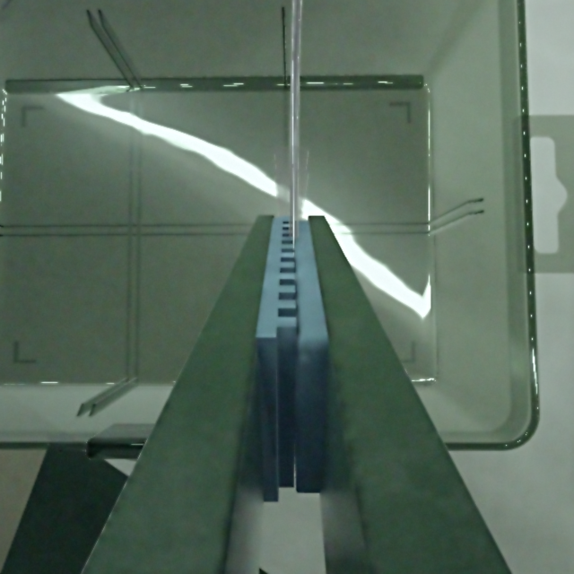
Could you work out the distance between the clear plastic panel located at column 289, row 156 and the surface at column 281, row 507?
Approximately 4.6 in
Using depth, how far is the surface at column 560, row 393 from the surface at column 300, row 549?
Approximately 4.1 in
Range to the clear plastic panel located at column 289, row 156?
Approximately 2.8 in
